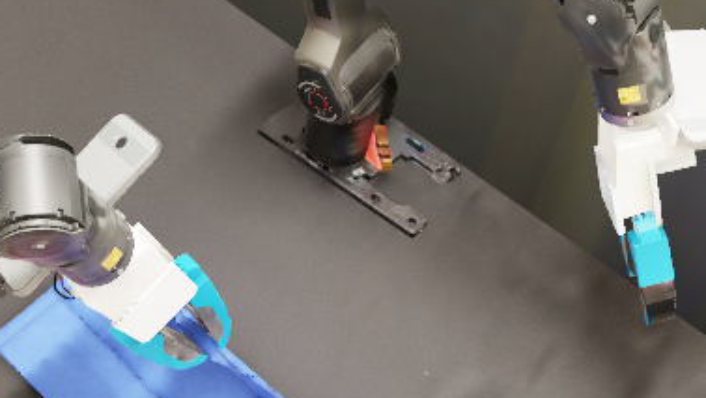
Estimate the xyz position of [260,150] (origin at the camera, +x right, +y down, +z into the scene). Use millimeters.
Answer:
(-97, -51, 1221)

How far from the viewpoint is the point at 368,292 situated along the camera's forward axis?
45.22 inches

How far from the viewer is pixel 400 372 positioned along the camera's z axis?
1.11m

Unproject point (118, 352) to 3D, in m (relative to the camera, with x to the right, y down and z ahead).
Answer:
(-0.221, 0.145, 1.084)

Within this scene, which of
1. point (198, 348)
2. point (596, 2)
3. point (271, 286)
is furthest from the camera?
point (271, 286)

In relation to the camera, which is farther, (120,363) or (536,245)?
(536,245)

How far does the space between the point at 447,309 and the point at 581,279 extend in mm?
142

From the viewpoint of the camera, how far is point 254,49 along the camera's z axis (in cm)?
128.7

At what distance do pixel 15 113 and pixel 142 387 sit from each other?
0.35m

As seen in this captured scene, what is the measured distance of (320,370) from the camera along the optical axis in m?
1.10

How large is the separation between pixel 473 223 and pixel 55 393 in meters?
0.45

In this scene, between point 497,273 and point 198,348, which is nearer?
point 198,348

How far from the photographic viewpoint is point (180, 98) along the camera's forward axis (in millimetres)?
1245

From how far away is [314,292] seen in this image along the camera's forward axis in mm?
1143

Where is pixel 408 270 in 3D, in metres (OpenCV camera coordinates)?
(0.055, 0.071, 1.166)

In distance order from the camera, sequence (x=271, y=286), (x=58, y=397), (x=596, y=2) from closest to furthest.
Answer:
(x=596, y=2) → (x=58, y=397) → (x=271, y=286)

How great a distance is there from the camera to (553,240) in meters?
1.20

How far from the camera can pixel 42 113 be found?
1219 millimetres

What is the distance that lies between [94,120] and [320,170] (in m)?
0.25

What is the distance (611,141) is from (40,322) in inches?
21.69

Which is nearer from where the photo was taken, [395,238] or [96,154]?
[96,154]

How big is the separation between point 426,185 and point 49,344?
417 mm

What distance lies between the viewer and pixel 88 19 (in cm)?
128.7
